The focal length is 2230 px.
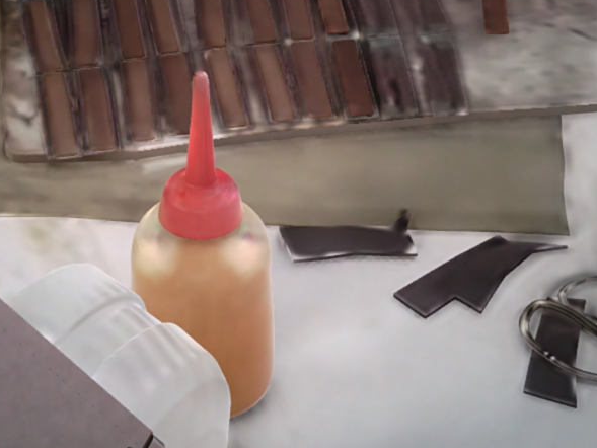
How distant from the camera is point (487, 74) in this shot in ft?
3.81

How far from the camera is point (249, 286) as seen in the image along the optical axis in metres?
0.94

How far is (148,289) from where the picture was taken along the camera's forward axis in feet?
3.09

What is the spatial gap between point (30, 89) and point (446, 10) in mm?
229

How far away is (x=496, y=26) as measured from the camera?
1191mm

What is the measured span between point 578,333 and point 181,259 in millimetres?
204

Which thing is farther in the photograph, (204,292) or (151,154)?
(151,154)

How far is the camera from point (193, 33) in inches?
46.89

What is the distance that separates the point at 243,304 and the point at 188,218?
0.05 m

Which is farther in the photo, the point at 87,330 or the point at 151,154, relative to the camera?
the point at 151,154

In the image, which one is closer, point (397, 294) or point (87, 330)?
point (87, 330)

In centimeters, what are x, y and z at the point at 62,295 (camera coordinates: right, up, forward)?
(-7.8, -2.4, 73.6)

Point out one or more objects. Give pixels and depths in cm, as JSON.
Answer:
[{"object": "dark flat notched scrap", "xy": [473, 275], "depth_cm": 105.4}]

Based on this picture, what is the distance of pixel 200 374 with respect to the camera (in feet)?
2.48

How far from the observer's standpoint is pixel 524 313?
1033 mm

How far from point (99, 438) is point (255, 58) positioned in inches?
22.94

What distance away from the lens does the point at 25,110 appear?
1.14m

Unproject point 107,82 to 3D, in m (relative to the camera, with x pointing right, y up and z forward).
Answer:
(-0.099, 0.074, 1.158)
